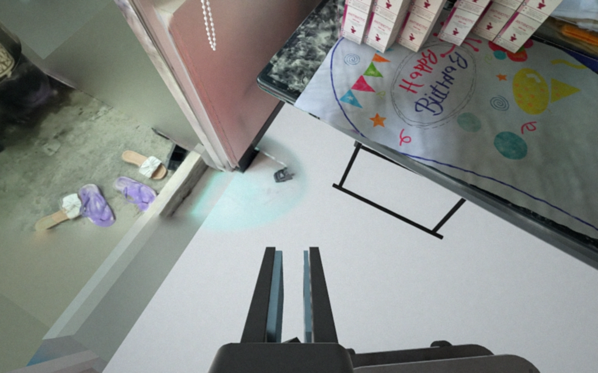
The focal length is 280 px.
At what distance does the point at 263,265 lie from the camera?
11.0 cm

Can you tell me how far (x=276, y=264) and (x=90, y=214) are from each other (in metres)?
1.39

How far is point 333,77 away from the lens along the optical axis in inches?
29.54

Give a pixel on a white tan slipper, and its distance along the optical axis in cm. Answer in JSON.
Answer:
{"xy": [69, 203], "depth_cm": 117.4}

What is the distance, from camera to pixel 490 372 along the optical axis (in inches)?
27.62

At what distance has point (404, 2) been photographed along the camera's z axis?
2.176 feet

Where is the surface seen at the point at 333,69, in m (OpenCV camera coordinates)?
(0.096, -0.324, 0.758)

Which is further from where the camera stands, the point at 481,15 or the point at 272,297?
the point at 481,15

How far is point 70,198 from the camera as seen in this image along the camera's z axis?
1.19m

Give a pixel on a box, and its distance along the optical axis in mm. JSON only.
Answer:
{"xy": [376, 32], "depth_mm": 749}

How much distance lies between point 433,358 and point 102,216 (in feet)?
4.47

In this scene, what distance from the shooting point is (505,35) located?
77.1 cm

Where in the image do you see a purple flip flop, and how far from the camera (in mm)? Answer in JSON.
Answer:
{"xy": [131, 186], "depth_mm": 1233}

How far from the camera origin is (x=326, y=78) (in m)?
0.75

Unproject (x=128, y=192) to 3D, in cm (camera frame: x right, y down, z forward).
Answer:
(-75.9, 2.5, 122.3)

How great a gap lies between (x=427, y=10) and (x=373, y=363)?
3.274 ft

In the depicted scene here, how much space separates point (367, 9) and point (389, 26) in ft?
0.24

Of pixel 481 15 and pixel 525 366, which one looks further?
pixel 481 15

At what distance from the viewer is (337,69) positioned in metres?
0.76

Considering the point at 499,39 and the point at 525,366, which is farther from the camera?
the point at 499,39
